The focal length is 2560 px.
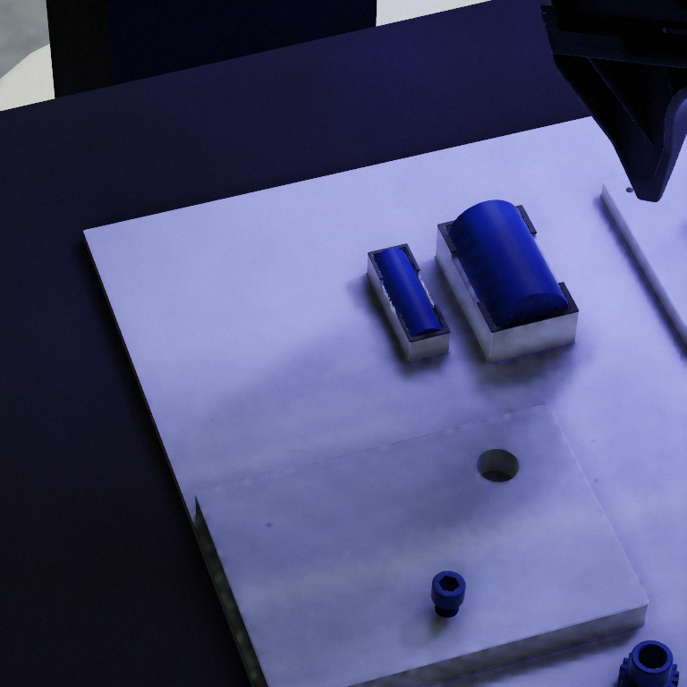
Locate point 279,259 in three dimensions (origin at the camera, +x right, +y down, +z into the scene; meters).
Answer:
(-0.028, -0.036, 1.111)

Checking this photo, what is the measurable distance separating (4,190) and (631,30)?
0.32 m

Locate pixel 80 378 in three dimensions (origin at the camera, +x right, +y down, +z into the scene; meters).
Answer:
(-0.110, 0.015, 1.072)

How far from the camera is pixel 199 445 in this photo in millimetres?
1041

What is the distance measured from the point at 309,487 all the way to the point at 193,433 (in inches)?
2.46

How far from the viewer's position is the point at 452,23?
122.6 cm

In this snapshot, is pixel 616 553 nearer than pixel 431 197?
Yes

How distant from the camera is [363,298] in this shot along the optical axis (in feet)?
3.60

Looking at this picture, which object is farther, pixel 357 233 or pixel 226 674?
pixel 357 233

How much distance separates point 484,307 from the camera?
3.502ft

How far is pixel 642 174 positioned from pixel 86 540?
266 mm

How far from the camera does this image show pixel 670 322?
3.578ft

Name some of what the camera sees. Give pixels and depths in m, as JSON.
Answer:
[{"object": "thin blue rod", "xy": [405, 298], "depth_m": 1.077}, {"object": "large blue cylinder", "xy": [493, 227], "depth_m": 1.080}]

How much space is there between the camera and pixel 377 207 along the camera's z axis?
1134mm

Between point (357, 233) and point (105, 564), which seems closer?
point (105, 564)

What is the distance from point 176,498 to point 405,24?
12.04 inches

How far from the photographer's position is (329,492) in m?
1.01

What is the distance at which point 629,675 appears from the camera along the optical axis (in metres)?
0.96
